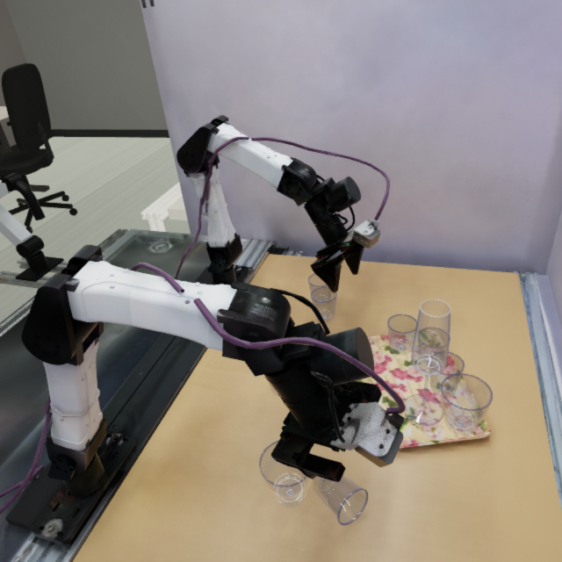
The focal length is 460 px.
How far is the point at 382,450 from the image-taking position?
1.681ft

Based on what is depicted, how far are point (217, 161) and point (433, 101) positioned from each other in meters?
0.544

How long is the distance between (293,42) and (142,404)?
0.928 metres

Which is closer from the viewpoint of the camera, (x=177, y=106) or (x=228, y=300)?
(x=228, y=300)

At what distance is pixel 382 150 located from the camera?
1233 millimetres

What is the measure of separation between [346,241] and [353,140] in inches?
15.24

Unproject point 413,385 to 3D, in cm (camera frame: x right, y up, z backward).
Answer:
(26.9, -21.1, -94.3)

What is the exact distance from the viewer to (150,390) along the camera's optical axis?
99.0 cm

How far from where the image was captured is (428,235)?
1323 millimetres

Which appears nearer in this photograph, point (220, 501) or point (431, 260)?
point (220, 501)

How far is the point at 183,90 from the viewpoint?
1.316m

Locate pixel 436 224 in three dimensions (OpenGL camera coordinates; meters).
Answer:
(0.436, 0.158, -1.297)

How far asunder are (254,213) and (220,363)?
22.82 inches

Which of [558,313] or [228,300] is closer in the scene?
[228,300]

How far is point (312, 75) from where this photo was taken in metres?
1.185

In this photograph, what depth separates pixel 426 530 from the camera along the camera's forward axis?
70.7cm

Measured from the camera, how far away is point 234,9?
115.8 centimetres
